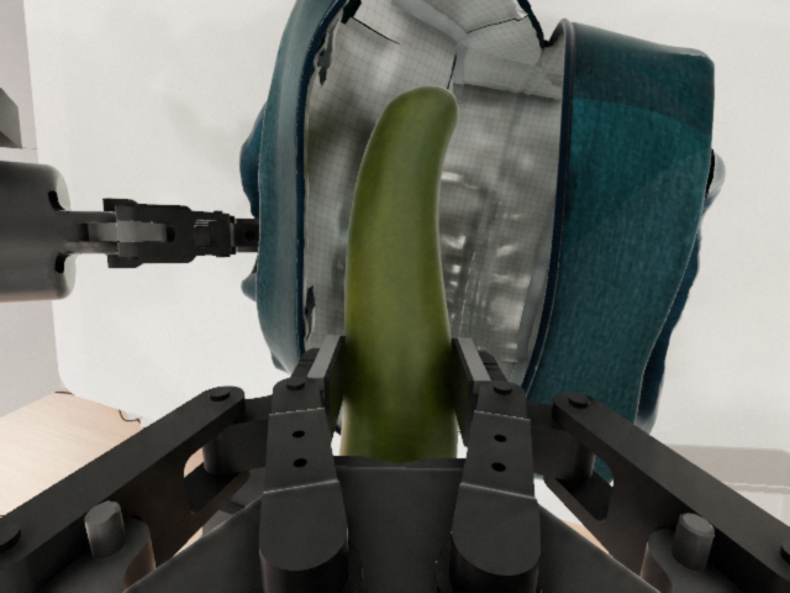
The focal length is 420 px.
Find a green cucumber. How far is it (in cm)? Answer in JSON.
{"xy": [379, 361], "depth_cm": 13.9}
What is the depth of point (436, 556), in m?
0.06
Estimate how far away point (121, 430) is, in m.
1.48
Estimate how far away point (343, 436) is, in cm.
14.7
